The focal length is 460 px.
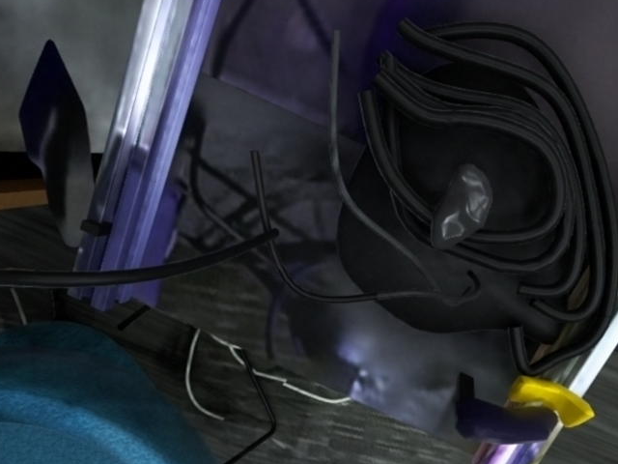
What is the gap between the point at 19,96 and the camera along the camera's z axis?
19.76 inches

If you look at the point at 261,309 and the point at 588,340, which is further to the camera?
the point at 261,309

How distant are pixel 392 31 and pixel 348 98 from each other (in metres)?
0.040

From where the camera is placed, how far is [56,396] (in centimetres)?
60.2

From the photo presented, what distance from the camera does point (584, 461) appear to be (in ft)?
3.305

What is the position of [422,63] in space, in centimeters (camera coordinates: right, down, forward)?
(6.1, -8.7, 24.5)

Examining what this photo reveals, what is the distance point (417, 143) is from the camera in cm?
22.8

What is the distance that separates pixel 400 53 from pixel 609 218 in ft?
0.442

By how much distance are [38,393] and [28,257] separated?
2.827ft

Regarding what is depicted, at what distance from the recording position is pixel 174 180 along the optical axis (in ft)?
0.968

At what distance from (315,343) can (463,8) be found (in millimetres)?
204

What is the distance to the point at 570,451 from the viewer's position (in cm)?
101.4

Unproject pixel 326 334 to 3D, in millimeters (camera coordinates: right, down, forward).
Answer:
(12, 65, 284)

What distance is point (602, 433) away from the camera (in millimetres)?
986

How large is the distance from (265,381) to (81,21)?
2.997ft

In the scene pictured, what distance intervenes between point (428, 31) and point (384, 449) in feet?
3.788

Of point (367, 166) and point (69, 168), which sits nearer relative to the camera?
point (367, 166)

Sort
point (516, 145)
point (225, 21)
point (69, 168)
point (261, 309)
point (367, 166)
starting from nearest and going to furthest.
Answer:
1. point (516, 145)
2. point (367, 166)
3. point (225, 21)
4. point (261, 309)
5. point (69, 168)

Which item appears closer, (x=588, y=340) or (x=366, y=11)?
(x=588, y=340)

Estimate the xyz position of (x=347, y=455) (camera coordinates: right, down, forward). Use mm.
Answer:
(104, 603, 1180)

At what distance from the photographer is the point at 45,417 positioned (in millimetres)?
589

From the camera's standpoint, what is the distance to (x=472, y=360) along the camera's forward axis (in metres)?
0.261

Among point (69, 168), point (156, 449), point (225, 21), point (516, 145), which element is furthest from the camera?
point (156, 449)
